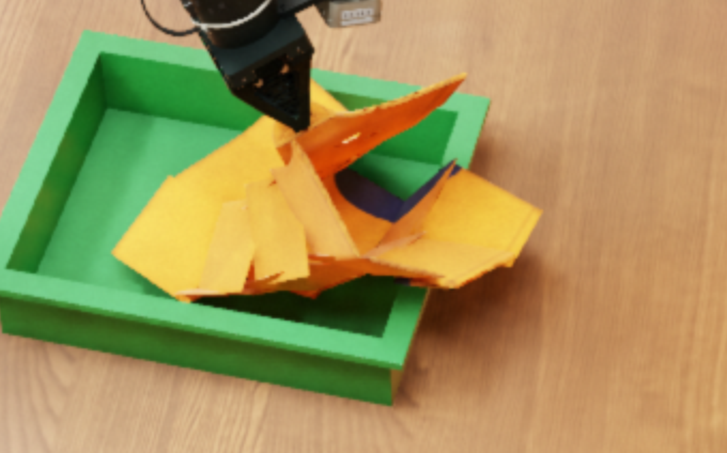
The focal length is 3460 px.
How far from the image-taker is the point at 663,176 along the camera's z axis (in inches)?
114.69

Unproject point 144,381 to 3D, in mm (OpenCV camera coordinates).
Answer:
(-177, 125, 2782)

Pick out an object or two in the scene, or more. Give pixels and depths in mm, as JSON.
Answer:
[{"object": "shirt", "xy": [268, 221], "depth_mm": 2708}]

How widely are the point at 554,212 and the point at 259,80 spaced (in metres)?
0.452

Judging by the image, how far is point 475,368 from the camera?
2781 millimetres

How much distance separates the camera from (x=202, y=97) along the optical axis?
2.937m

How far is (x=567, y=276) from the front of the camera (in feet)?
9.325

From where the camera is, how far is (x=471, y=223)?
2754mm

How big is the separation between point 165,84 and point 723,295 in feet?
1.666

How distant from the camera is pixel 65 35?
3047 millimetres

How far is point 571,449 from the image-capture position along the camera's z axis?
272.3cm

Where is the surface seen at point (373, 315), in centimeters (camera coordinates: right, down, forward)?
(0.8, 7.2, 281.5)

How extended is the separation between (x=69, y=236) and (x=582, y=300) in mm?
432

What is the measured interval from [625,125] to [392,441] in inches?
15.47

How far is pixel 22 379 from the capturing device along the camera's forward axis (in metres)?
2.787
